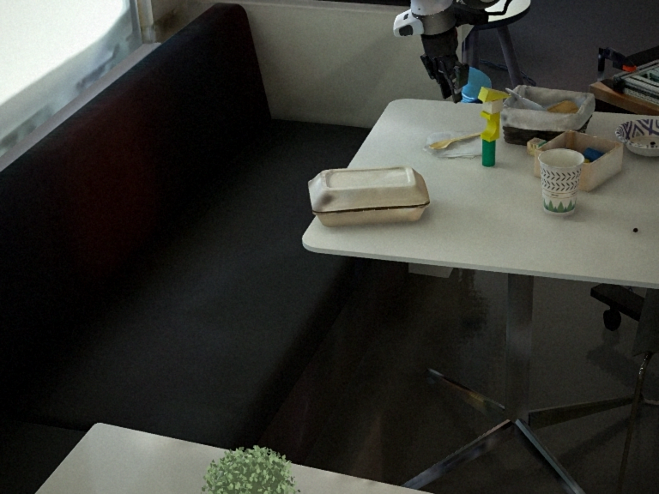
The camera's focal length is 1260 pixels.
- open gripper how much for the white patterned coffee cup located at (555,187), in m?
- 0.07 m
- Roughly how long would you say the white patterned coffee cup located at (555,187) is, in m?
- 0.13 m
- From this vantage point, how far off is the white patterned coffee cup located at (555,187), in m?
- 2.44 m
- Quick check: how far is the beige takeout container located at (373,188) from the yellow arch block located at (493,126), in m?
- 0.36 m
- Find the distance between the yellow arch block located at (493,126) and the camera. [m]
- 2.65 m
